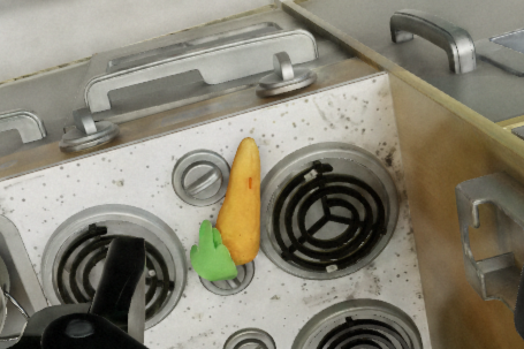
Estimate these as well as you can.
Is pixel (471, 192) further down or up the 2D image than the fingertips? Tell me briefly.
In the 2D image, pixel (471, 192) appears further up.
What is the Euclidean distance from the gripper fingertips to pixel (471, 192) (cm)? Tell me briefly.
Roughly 27.4 cm.
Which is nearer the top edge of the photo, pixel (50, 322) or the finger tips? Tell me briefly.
The finger tips are closer to the top edge than pixel (50, 322).
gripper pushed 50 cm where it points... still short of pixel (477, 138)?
nope
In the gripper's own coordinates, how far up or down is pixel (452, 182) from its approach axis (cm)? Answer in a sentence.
It's 10.5 cm down in the gripper's frame.
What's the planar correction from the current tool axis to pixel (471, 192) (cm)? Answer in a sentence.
Move 12.6 cm right and 7.1 cm down.
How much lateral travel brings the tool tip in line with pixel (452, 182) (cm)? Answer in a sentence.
It's 15.6 cm right.
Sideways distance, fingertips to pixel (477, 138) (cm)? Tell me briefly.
Something like 14.7 cm right.
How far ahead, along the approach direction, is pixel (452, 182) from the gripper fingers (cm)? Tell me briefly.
34.4 cm or so.
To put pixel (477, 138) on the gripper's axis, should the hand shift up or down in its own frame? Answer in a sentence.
It's down in the gripper's frame.
